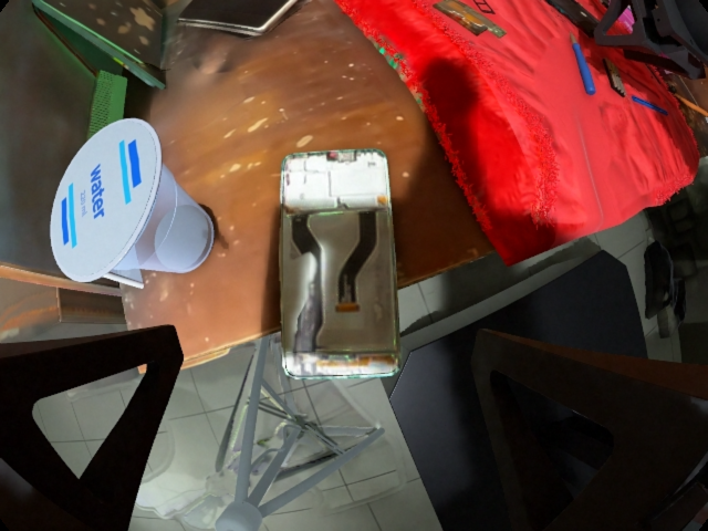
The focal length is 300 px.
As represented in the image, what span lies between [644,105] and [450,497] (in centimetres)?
67.2

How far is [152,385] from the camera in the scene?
0.072 metres

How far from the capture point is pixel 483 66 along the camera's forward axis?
0.177m

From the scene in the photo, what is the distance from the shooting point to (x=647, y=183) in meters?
0.185

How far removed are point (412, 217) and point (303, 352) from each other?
0.108 metres

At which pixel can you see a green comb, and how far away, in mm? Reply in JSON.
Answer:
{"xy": [121, 82], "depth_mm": 208}

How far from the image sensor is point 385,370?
0.170 metres

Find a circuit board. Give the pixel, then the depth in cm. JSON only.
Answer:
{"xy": [468, 20], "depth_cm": 19.2}

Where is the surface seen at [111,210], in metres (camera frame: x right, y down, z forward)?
(-0.102, -0.023, 0.096)

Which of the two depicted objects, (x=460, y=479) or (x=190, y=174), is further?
(x=460, y=479)

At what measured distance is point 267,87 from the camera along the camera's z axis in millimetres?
209

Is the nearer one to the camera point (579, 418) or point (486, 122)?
point (486, 122)

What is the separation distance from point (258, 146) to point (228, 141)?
27 millimetres

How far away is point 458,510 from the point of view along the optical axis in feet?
1.340

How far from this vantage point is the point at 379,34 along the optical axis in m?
0.202

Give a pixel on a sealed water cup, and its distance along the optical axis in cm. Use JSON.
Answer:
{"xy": [165, 225], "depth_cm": 12.0}

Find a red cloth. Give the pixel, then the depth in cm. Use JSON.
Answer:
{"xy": [521, 100], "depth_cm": 17.3}

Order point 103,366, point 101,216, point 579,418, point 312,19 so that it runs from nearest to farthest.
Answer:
point 103,366 → point 101,216 → point 312,19 → point 579,418

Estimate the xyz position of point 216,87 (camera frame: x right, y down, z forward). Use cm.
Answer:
(-12.0, -15.5, 21.1)

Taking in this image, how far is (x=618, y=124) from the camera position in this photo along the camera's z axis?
0.198 metres

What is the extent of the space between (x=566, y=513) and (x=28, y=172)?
0.278m
